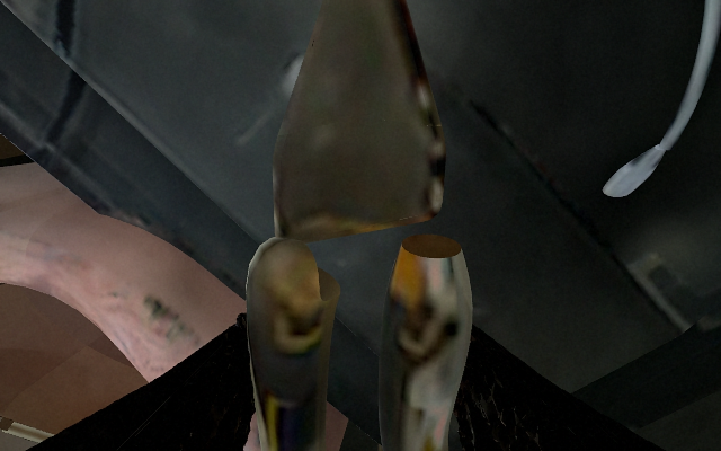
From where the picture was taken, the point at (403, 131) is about seven centimetres away.
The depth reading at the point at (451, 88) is thirteen centimetres.
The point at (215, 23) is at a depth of twelve centimetres.
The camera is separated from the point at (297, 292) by seven centimetres.
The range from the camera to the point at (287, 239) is eight centimetres.
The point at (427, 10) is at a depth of twelve centimetres.
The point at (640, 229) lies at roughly fourteen centimetres from the camera.
